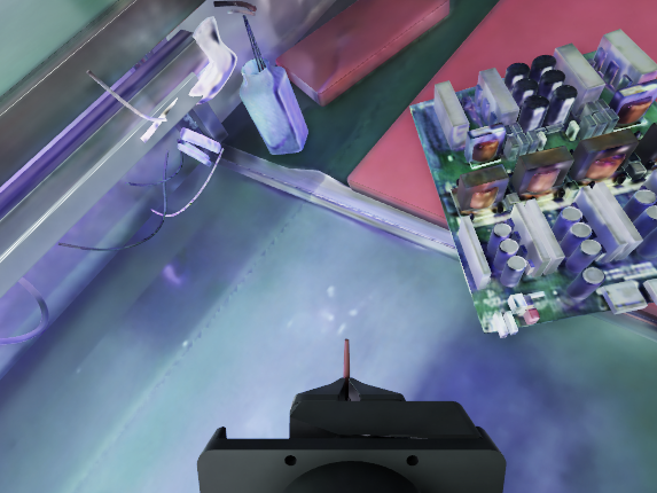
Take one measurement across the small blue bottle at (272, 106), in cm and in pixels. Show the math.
Real size ≈ 7.5 cm
Endpoints: (250, 115), (295, 98)
Size in pixels = sqrt((295 - 250)^2 + (115 - 98)^2) = 48 px
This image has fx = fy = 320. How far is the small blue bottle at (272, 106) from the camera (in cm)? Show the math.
Distance from the camera = focal length * real size / size in pixels = 320 * 7.5 / 48 = 50.0 cm
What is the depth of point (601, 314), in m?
0.329
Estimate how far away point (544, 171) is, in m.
0.330
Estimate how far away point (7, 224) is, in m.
0.210
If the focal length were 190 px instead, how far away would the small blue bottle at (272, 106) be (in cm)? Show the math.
Distance from the camera = focal length * real size / size in pixels = 190 * 7.5 / 48 = 29.7 cm
